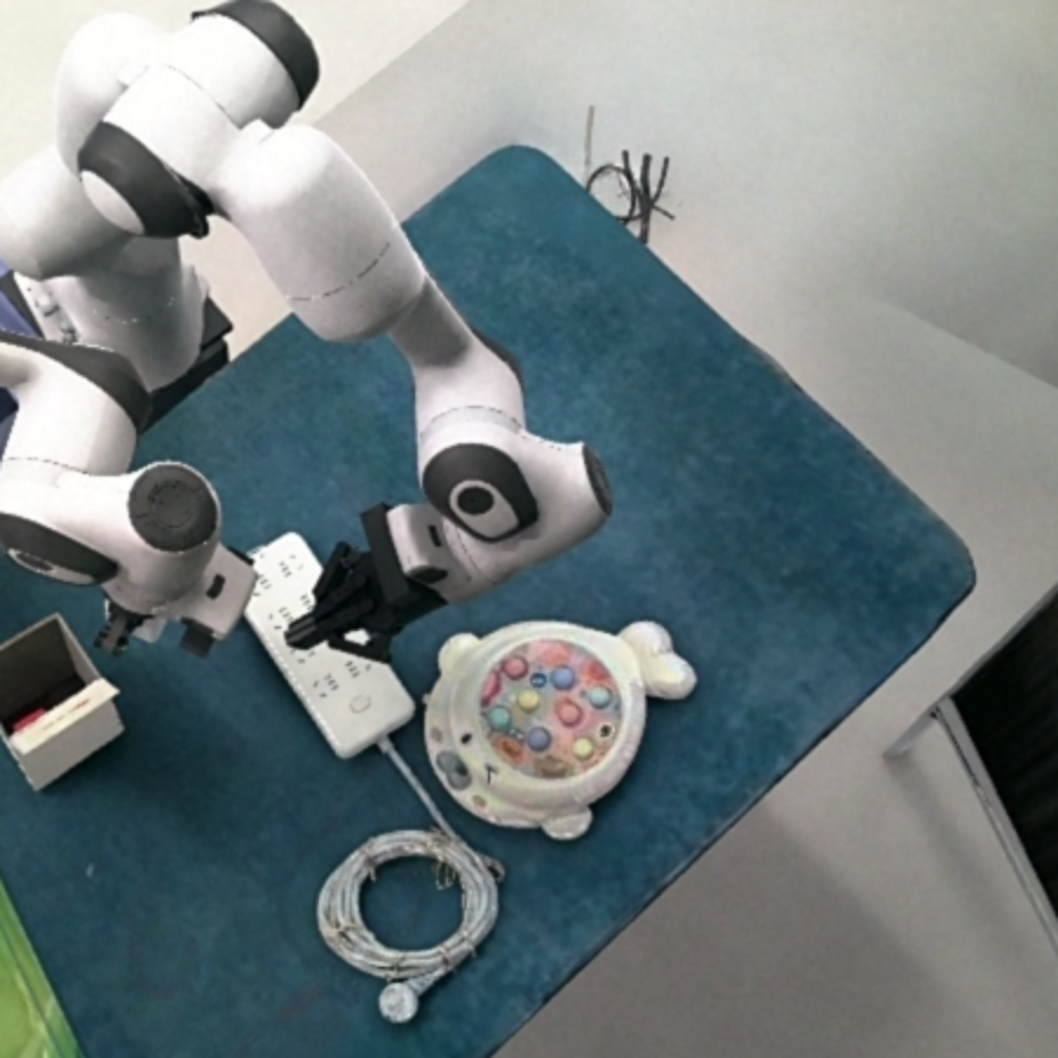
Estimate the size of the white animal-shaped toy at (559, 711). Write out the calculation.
Physical size ~ 22.0 cm
Opposite edges: (559, 621), (559, 839)
Size in pixels = 839 - 621 = 218 px
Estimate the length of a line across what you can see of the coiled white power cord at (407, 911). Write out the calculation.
Physical size ~ 16.1 cm
Opposite edges: (353, 963), (471, 850)
Size in pixels = sqrt((471 - 353)**2 + (963 - 850)**2) = 163 px
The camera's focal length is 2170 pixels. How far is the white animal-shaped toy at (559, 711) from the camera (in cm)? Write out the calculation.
Distance from the camera = focal length * physical size / size in pixels = 2170 * 22.0 / 218 = 219.0 cm
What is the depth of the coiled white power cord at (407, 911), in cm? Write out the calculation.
Distance from the camera = focal length * physical size / size in pixels = 2170 * 16.1 / 163 = 214.3 cm
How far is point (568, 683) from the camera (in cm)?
217.4
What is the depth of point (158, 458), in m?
2.31
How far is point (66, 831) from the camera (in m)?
2.17
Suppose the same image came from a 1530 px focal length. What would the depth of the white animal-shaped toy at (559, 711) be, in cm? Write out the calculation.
Distance from the camera = focal length * physical size / size in pixels = 1530 * 22.0 / 218 = 154.4 cm
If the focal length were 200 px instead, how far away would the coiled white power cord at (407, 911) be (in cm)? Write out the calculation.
Distance from the camera = focal length * physical size / size in pixels = 200 * 16.1 / 163 = 19.8 cm
